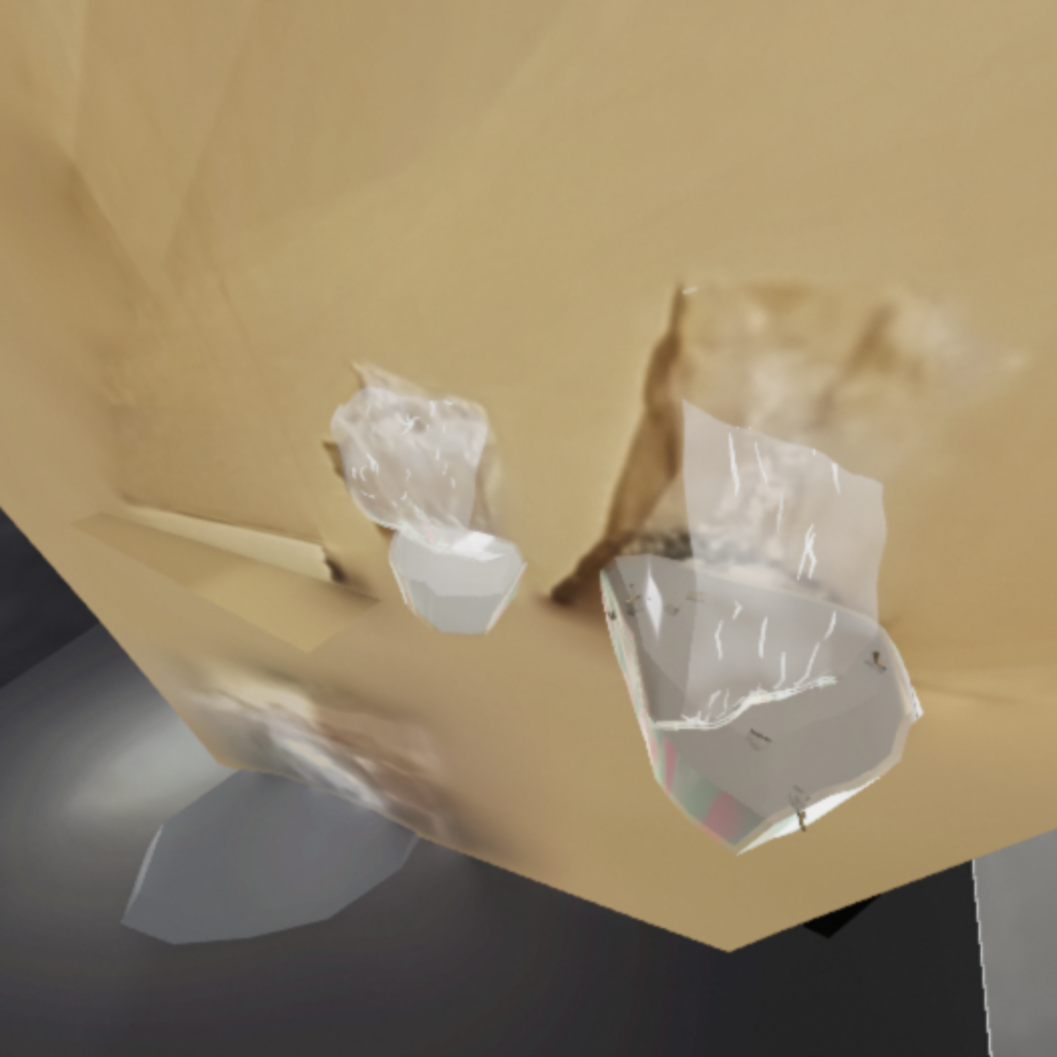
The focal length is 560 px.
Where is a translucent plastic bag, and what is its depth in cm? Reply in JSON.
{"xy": [268, 856], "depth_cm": 76.9}
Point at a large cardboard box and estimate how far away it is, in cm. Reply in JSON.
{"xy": [290, 596], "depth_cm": 40.1}
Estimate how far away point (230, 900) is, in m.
0.738
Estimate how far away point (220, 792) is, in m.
0.844
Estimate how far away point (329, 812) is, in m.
0.809
